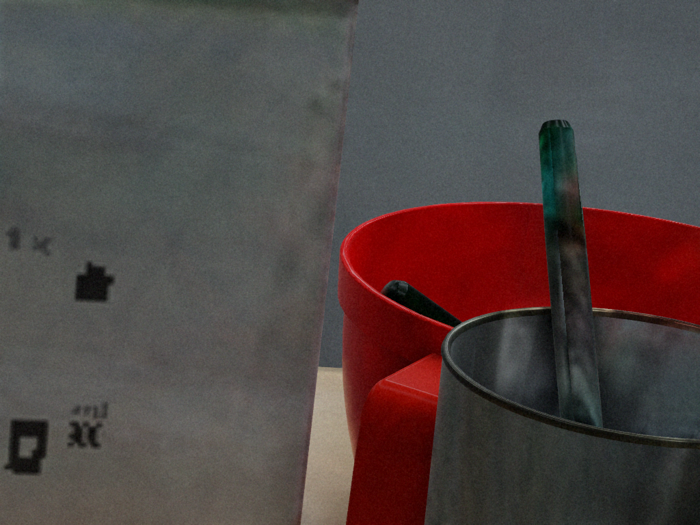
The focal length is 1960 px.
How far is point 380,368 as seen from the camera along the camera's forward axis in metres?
0.46

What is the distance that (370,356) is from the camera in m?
0.46

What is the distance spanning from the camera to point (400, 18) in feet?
6.26

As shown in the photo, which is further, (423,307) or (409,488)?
(423,307)

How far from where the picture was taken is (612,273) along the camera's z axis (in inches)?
21.71

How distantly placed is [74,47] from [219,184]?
0.04 metres

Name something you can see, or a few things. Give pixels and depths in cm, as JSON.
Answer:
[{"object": "pen", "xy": [555, 203], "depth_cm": 40.3}]

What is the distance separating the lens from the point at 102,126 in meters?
0.42

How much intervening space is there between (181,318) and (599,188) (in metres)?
1.44

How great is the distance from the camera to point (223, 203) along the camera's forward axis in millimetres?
434

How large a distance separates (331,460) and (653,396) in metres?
0.17

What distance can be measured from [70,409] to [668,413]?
0.13 metres

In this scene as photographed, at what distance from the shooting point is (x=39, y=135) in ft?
1.39

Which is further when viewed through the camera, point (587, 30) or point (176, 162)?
point (587, 30)

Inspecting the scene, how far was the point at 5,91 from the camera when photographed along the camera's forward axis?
0.42 meters

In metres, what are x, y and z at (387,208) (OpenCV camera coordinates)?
(0.037, -0.054, 1.961)

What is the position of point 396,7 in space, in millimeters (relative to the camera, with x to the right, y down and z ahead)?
(45, -249, 1908)

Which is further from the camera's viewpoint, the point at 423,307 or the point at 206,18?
the point at 423,307
